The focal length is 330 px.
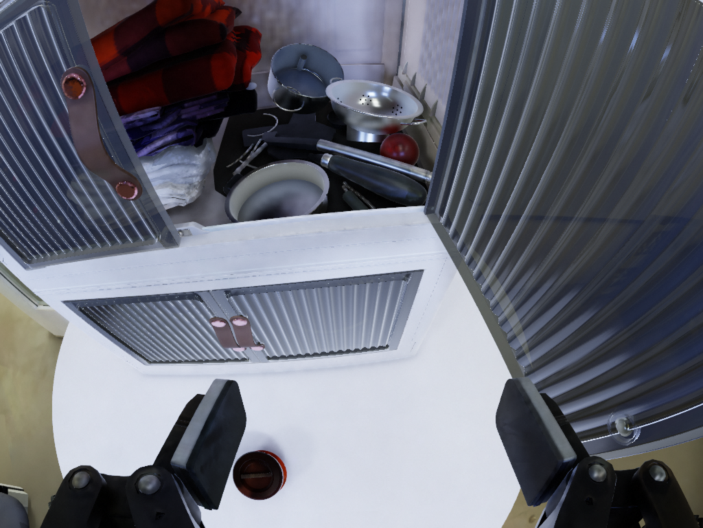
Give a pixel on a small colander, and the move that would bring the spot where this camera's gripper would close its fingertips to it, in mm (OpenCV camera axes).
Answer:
[370,113], offset (10, -174, 161)

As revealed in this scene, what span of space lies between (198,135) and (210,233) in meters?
0.095

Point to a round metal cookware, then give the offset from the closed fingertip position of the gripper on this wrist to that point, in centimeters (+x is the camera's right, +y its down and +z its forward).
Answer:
(298, 64), offset (-7.2, -28.4, 23.6)

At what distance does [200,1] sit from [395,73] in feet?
0.908

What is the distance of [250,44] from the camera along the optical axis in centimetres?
26.3

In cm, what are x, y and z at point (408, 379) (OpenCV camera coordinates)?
(8.8, 17.7, 47.2)

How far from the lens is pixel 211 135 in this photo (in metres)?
0.273

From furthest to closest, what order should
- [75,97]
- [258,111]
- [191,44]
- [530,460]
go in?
[258,111], [191,44], [75,97], [530,460]

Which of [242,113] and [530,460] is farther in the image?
[242,113]

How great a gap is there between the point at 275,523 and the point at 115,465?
284mm

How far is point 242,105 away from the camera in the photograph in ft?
0.852

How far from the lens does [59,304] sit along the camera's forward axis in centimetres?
26.4

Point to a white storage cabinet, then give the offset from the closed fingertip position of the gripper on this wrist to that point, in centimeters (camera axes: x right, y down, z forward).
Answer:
(265, 325), offset (-10.4, 2.9, 24.8)

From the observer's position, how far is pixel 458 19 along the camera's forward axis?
202 millimetres

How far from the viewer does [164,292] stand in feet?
0.874

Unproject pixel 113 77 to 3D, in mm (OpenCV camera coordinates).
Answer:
(-205, -161, 195)

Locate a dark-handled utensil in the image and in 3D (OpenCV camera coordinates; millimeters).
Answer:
[400, 188], at (42, -64, 269)

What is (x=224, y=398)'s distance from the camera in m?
0.082

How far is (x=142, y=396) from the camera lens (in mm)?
438

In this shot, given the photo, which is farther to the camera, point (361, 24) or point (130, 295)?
point (361, 24)

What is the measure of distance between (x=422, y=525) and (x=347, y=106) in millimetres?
519
